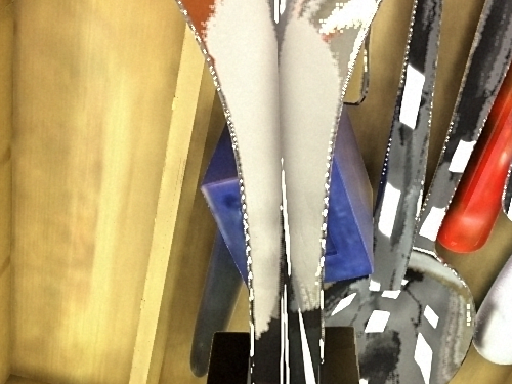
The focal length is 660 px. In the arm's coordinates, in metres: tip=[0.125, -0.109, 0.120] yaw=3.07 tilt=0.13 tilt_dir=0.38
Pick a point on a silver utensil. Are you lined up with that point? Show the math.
Silver utensil: at (387, 275)
Going straight down, the gripper lands at: (318, 201)
Gap right in the picture ~ 0.022 m
Gap up in the picture ~ -0.049 m
Picture right, in the arm's axes = (cos(yaw), sin(yaw)) = (cos(3.07), sin(3.07)) = (-0.997, 0.072)
Picture up, in the arm's axes = (-sin(yaw), cos(yaw)) = (-0.072, -0.997)
Move = gap right * picture right + gap up * picture up = 0.022 * (-0.997, 0.072) + (-0.049) * (-0.072, -0.997) = (-0.018, 0.050) m
New position = tip + move = (0.125, -0.109) + (-0.018, 0.050) = (0.107, -0.059) m
Length of the move = sqrt((-0.018)**2 + 0.050**2) = 0.053 m
Lined up (within 0.02 m)? 0.053 >= 0.02, so no
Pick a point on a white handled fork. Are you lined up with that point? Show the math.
White handled fork: at (506, 332)
Going straight down, the gripper lands at: (318, 201)
Gap right in the picture ~ 0.066 m
Gap up in the picture ~ -0.070 m
Picture right, in the arm's axes = (cos(yaw), sin(yaw)) = (cos(3.07), sin(3.07)) = (-0.997, 0.072)
Picture up, in the arm's axes = (-sin(yaw), cos(yaw)) = (-0.072, -0.997)
Move = gap right * picture right + gap up * picture up = 0.066 * (-0.997, 0.072) + (-0.070) * (-0.072, -0.997) = (-0.061, 0.075) m
New position = tip + move = (0.125, -0.109) + (-0.061, 0.075) = (0.064, -0.034) m
Length of the move = sqrt((-0.061)**2 + 0.075**2) = 0.097 m
Lined up (within 0.02 m)? 0.097 >= 0.02, so no
